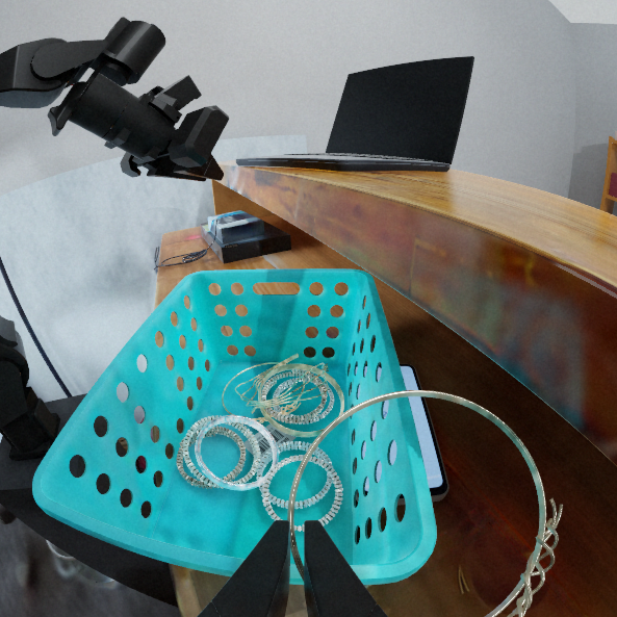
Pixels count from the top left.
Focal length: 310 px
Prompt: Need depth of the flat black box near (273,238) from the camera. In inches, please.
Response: The flat black box near (273,238) is at a depth of 28.1 in.

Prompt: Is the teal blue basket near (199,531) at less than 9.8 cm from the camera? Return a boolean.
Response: False

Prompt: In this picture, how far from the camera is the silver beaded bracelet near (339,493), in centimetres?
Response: The silver beaded bracelet near (339,493) is at a depth of 20.7 cm.

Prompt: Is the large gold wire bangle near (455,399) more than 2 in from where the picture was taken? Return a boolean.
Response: True

